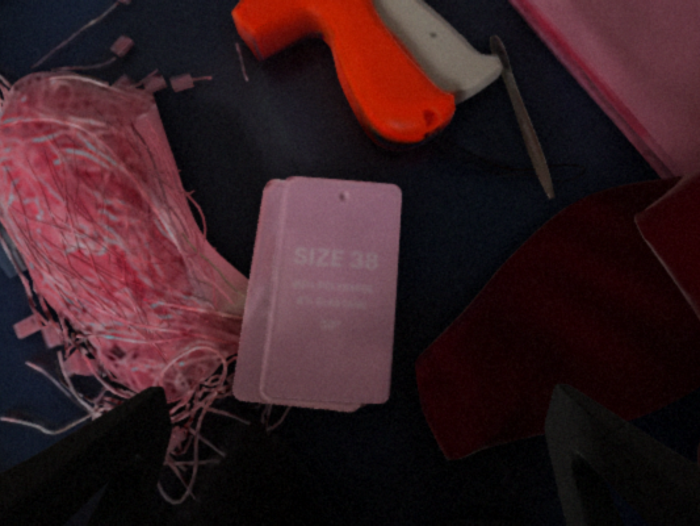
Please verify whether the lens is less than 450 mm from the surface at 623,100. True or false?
True
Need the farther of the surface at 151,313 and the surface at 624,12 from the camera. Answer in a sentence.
The surface at 624,12 is more distant.
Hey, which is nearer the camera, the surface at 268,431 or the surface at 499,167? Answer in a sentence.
The surface at 268,431 is closer.
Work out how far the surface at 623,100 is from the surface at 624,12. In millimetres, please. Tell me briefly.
Around 49 mm, point to point.
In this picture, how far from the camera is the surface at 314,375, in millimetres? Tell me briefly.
Maybe 180 mm.
